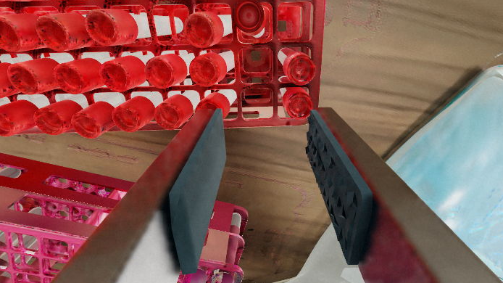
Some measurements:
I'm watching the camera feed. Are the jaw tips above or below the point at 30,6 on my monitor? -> below
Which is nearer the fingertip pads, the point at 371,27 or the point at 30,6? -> point at 30,6
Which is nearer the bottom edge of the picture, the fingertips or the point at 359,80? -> the fingertips
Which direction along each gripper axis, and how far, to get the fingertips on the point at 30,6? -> left: 10.7 cm, then up: 4.5 cm, then forward: 4.8 cm
